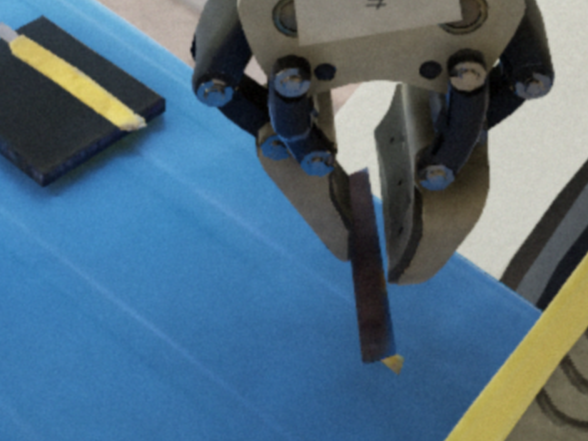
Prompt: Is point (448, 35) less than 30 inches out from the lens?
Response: yes

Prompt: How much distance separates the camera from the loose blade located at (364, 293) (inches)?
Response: 21.8

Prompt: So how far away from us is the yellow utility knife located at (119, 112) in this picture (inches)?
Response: 25.8

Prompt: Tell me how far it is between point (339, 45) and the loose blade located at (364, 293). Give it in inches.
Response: 3.4

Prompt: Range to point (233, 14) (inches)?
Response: 19.6

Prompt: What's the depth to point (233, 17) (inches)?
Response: 19.6

